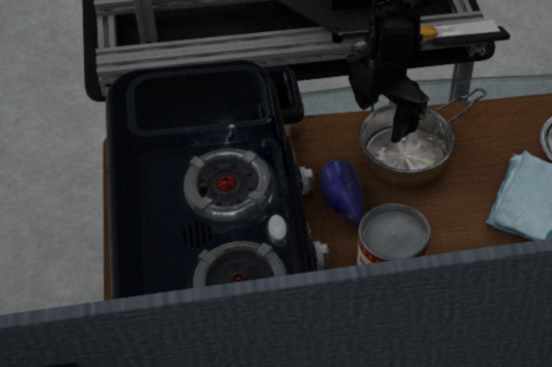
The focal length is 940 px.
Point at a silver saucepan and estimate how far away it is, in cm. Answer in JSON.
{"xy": [418, 151], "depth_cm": 99.8}
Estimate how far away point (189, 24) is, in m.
1.174
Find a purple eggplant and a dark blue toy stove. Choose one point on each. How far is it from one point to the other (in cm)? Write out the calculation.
Purple eggplant: at (338, 194), depth ≈ 91.3 cm
Dark blue toy stove: at (177, 165), depth ≈ 91.5 cm
Gap across the image ≈ 15.9 cm
Depth gap = 91.5 - 91.3 = 0.2 cm
Distance = √(gap across the image² + depth gap²) = √(15.9² + 0.2²) = 15.9 cm
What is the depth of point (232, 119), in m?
0.996
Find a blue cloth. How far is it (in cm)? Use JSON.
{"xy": [540, 187], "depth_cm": 96.3}
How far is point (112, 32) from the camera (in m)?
1.126
